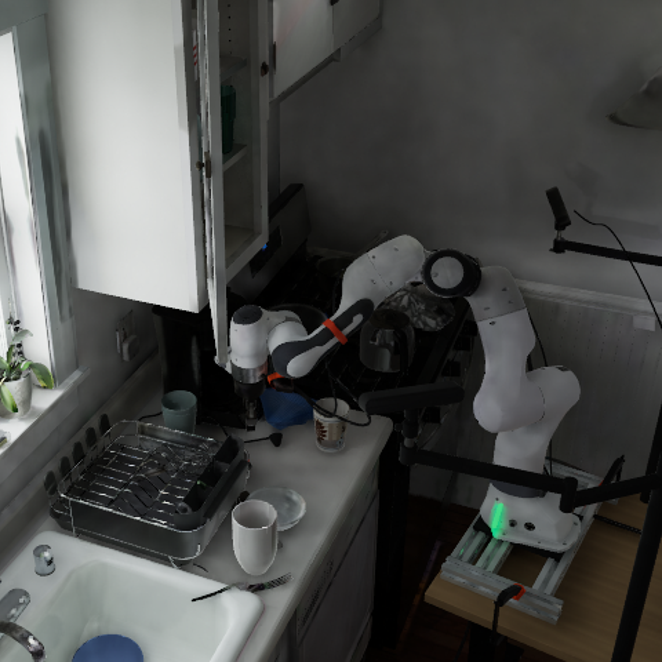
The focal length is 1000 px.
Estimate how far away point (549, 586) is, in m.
2.171
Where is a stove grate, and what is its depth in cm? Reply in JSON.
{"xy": [432, 362], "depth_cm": 274.4}
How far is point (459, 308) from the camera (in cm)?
300.0
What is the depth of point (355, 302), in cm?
221.4
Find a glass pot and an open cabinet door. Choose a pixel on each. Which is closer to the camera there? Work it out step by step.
Glass pot: pixel (397, 331), depth ≈ 262.2 cm
Open cabinet door: pixel (214, 218), depth ≈ 174.8 cm
Depths: 174.8 < 262.2
Closer: open cabinet door
